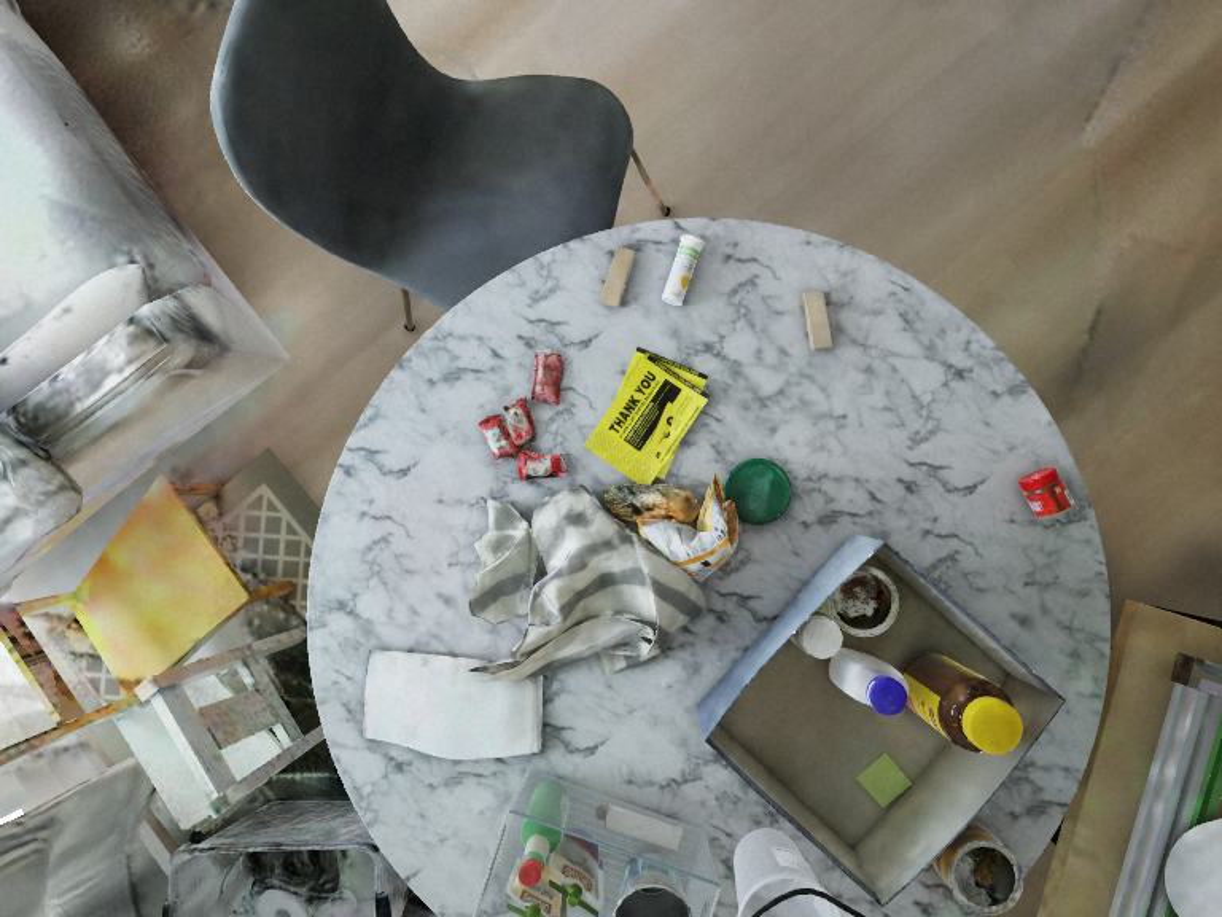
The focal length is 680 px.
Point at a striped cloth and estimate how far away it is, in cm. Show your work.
Location: (610, 583)
Opposite edges: (474, 588), (687, 573)
Size in pixels = √((687 - 474)² + (588 - 573)²) = 214 px
Actual size ≈ 27.0 cm
Distance from the camera = focal length × actual size / size in pixels = 680 × 27.0 / 214 = 85.8 cm
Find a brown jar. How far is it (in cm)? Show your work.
Location: (942, 680)
Opposite edges: (934, 727), (968, 668)
Size in pixels = √((968 - 934)² + (727 - 668)²) = 68 px
Actual size ≈ 7.8 cm
Distance from the camera = focal length × actual size / size in pixels = 680 × 7.8 / 68 = 78.0 cm
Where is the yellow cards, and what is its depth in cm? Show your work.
Location: (630, 433)
Opposite edges: (615, 467), (678, 374)
Size in pixels = √((678 - 615)² + (467 - 374)²) = 112 px
Actual size ≈ 15.0 cm
Distance from the camera = focal length × actual size / size in pixels = 680 × 15.0 / 112 = 91.1 cm
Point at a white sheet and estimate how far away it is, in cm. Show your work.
Location: (393, 694)
Opposite edges: (364, 699), (542, 716)
Size in pixels = √((542 - 364)² + (716 - 699)²) = 179 px
Actual size ≈ 23.6 cm
Distance from the camera = focal length × actual size / size in pixels = 680 × 23.6 / 179 = 89.7 cm
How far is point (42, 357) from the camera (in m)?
1.23
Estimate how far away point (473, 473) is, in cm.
91.0
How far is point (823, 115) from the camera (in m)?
1.66
